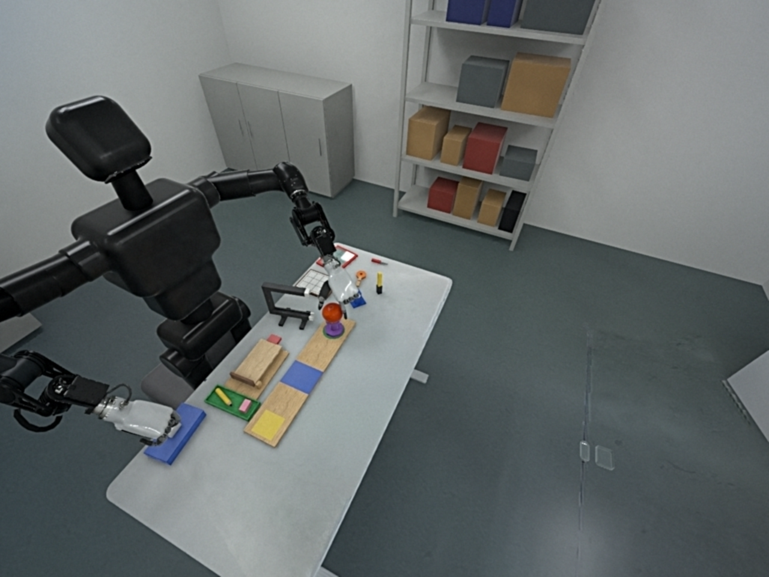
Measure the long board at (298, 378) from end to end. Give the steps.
True size: about 39.5 cm
Endpoints: (259, 439), (326, 335)
Size in the image = sqrt((326 - 259)^2 + (439 - 335)^2) = 124 px
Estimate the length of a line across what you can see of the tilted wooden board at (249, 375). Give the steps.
True size: about 28.1 cm
Endpoints: (225, 411), (277, 336)
Size in the image = sqrt((277 - 225)^2 + (411 - 336)^2) = 91 px
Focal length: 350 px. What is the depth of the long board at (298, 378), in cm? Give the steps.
Depth = focal length * true size / size in the image = 350 * 39.5 / 124 = 111.5 cm
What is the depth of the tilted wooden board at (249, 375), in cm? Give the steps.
Depth = focal length * true size / size in the image = 350 * 28.1 / 91 = 108.1 cm
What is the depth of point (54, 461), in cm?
157.0
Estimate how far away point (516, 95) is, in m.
2.133
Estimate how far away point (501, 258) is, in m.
2.665
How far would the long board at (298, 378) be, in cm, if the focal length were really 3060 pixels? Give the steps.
Depth = focal length * true size / size in the image = 3060 * 39.5 / 124 = 974.8 cm
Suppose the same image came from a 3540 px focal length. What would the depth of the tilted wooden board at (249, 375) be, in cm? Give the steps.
Depth = focal length * true size / size in the image = 3540 * 28.1 / 91 = 1093.1 cm
